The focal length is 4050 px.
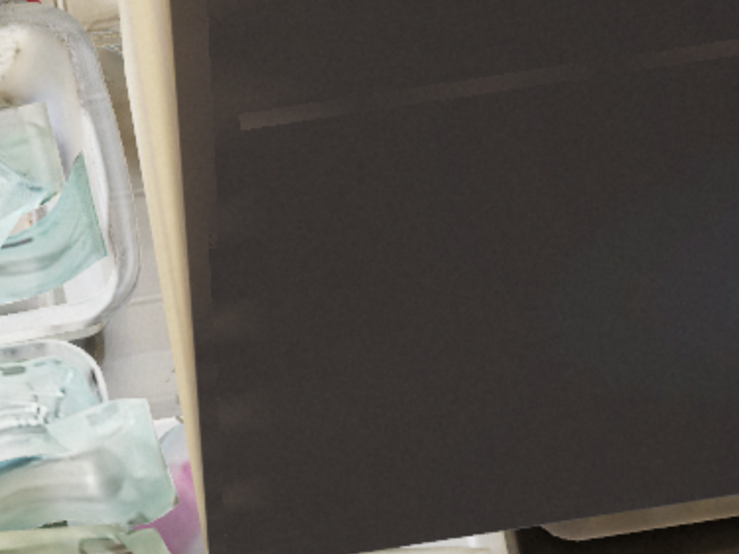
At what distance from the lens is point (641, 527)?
305.9 cm

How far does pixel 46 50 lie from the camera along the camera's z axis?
2291mm

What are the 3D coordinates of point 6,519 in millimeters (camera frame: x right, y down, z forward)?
(-192, 129, 2146)

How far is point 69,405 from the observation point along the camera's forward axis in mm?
2182

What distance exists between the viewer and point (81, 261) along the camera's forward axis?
7.356 ft

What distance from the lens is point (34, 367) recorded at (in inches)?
86.39

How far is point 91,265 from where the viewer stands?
2237mm

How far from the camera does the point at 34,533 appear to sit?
2136 millimetres

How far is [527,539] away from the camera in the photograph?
310.2 cm

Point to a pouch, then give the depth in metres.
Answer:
[16, 278], 2.247 metres
